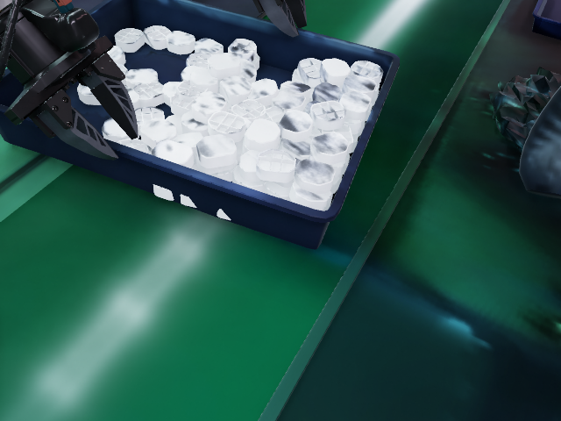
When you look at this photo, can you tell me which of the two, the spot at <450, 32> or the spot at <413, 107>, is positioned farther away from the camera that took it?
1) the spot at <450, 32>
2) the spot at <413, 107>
1
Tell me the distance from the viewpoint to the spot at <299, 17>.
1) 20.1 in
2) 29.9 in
2
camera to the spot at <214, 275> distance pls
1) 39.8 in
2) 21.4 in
2
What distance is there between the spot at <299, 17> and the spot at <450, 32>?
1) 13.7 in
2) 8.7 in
1
